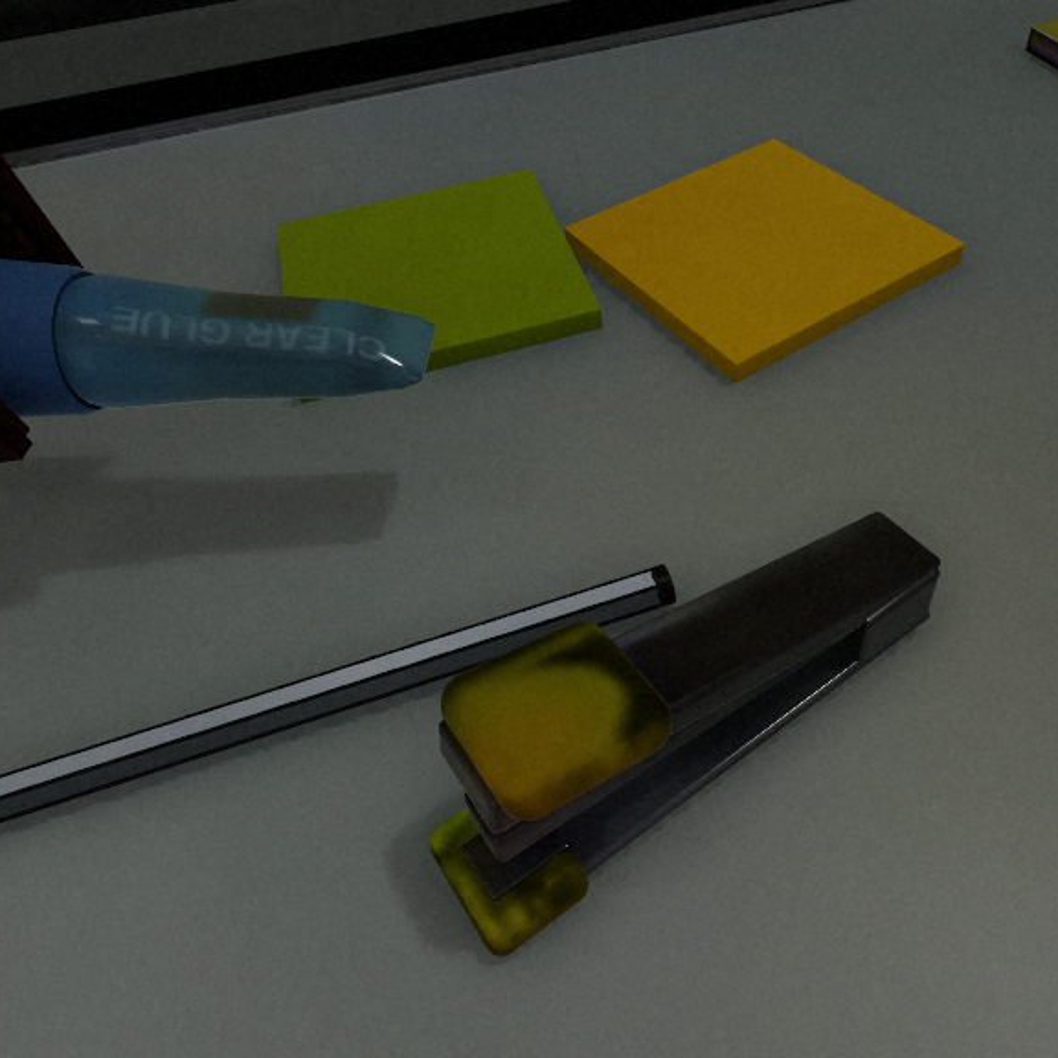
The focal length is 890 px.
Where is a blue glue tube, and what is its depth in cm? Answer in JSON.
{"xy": [125, 349], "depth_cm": 14.8}
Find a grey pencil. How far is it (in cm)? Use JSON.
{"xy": [445, 652], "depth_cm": 15.3}
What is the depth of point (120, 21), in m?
0.38
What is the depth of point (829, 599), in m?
0.14
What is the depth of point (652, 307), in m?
0.22
